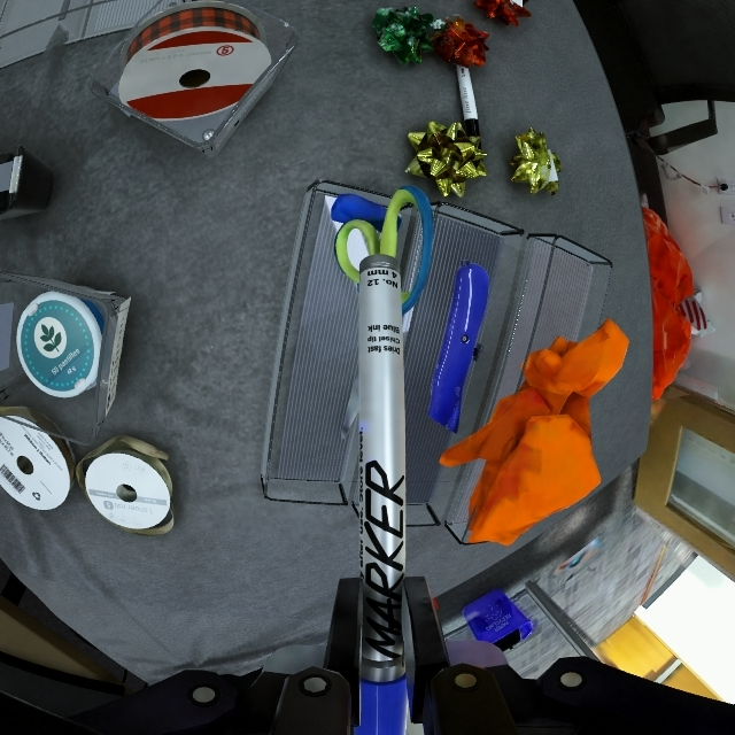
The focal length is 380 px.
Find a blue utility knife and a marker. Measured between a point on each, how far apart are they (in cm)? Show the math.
Blue utility knife: pixel (454, 368), depth ≈ 28.3 cm
Marker: pixel (384, 301), depth ≈ 10.4 cm
Offset across the image ≈ 6.4 cm
Depth offset = 28.3 − 10.4 = 17.9 cm
Total distance = √(offset across the image² + depth offset²) = √(6.4² + 17.9²) = 19.0 cm
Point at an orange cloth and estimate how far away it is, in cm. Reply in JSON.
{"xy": [534, 431], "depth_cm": 23.9}
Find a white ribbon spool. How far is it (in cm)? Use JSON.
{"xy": [113, 471], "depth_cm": 26.3}
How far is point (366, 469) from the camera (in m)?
0.095
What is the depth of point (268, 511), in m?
0.340
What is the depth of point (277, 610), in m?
0.382
